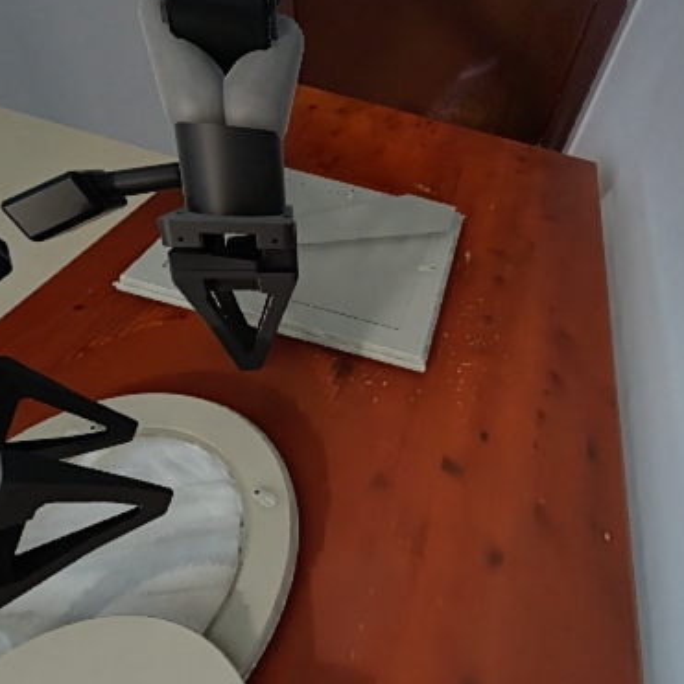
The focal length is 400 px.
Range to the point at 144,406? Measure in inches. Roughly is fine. Around 14 inches
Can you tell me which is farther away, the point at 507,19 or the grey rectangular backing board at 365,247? The point at 507,19
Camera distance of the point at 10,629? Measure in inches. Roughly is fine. Around 11 inches
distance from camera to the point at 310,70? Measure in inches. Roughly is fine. Around 55 inches
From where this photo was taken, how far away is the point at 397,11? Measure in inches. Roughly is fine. Around 46 inches
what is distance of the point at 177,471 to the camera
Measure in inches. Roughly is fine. Around 13 inches
